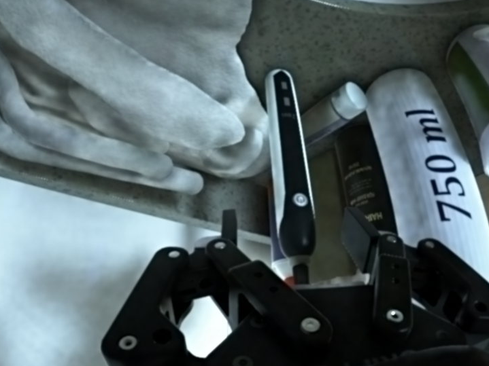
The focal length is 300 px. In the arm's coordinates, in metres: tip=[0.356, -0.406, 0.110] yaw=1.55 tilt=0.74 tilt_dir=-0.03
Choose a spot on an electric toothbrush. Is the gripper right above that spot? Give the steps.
Electric toothbrush: pixel (295, 184)
Where the gripper would land: (269, 60)
Error right in the picture: about 0.008 m
Error up in the picture: about -0.009 m
Picture right, in the arm's axes = (cos(yaw), sin(yaw)) = (cos(1.55), sin(1.55)) = (0.021, 1.000)
Picture up, in the arm's axes = (-sin(yaw), cos(yaw)) = (-1.000, 0.021)
Move = error right * picture right + error up * picture up = 0.008 * (0.021, 1.000) + (-0.009) * (-1.000, 0.021) = (0.009, 0.008) m
Goal = tip + move = (0.356, -0.406) + (0.009, 0.008) = (0.365, -0.398) m
Length of the move = sqrt(0.009^2 + 0.008^2) = 0.012 m
Lined up (within 0.02 m)? 0.012 < 0.02, so yes
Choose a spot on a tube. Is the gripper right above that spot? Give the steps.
Tube: pixel (328, 116)
Where the gripper would land: (269, 60)
Error right in the picture: about 0.054 m
Error up in the picture: about -0.038 m
Picture right, in the arm's axes = (cos(yaw), sin(yaw)) = (cos(1.55), sin(1.55)) = (0.021, 1.000)
Picture up, in the arm's axes = (-sin(yaw), cos(yaw)) = (-1.000, 0.021)
Move = error right * picture right + error up * picture up = 0.054 * (0.021, 1.000) + (-0.038) * (-1.000, 0.021) = (0.039, 0.053) m
Goal = tip + move = (0.356, -0.406) + (0.039, 0.053) = (0.395, -0.353) m
Length of the move = sqrt(0.039^2 + 0.053^2) = 0.066 m
Lined up (within 0.02 m)? 0.066 >= 0.02, so no
